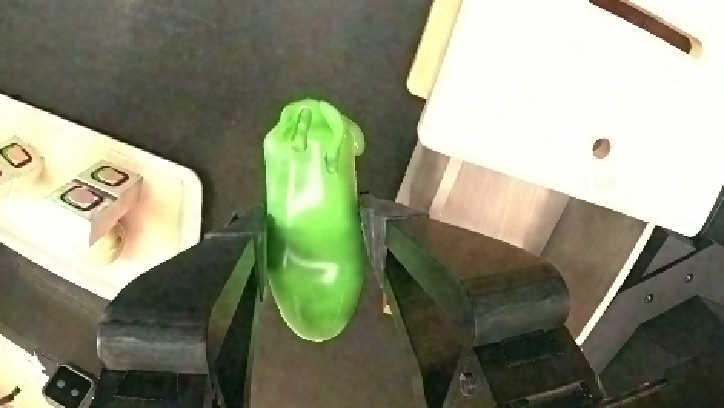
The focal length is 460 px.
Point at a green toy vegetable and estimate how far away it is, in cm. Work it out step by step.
Pixel: (302, 194)
Edges: (314, 98), (314, 340)
Size in pixels = 340 - 98 = 242 px
Real size ~ 7.4 cm
Distance = focal length * real size / size in pixels = 460 * 7.4 / 242 = 14.1 cm
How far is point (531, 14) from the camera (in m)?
0.142
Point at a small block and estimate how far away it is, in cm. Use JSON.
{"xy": [92, 217], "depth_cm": 24.6}
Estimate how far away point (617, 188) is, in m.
0.155
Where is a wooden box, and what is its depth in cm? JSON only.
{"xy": [620, 57], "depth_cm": 14.0}
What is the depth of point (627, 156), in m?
0.151
